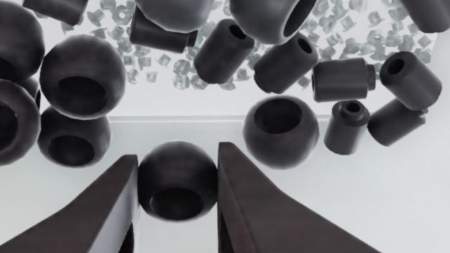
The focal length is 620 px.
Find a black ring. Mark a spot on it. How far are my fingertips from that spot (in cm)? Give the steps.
Where the fingertips would meet: at (178, 173), depth ≈ 12.9 cm
Black ring: at (191, 195), depth ≈ 13.3 cm
Ahead = object depth - fingertip depth = 13.3 - 12.9 = 0.4 cm
Right of the fingertips ≈ 0.3 cm
Down from the fingertips ≈ 0.5 cm
Straight-line distance = √(ahead² + right² + down²) = √(0.4² + 0.3² + 0.5²) = 0.7 cm
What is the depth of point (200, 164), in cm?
12.3
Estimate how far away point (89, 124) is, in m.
0.14
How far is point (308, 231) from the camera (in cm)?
7.6
